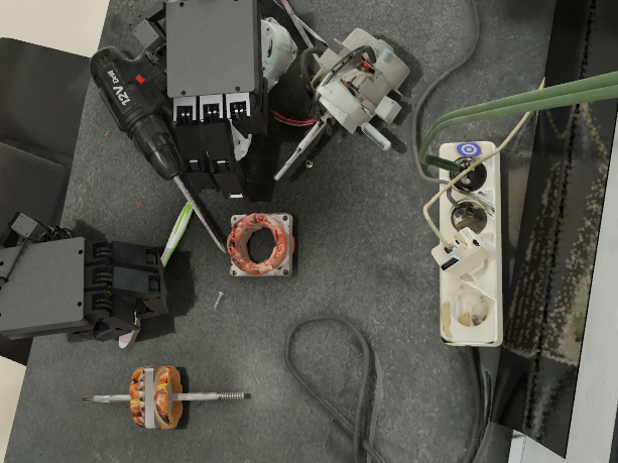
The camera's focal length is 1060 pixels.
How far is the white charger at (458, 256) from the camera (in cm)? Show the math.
Physical span ~ 4.6 cm
Opposite edges: (441, 268), (481, 242)
Span in the image = sqrt((481 - 441)**2 + (268 - 242)**2) = 48 px
Depth = focal length * physical span / span in the image = 1060 * 4.6 / 48 = 101.6 cm
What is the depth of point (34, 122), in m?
1.787
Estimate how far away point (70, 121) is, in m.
1.760
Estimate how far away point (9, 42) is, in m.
1.835
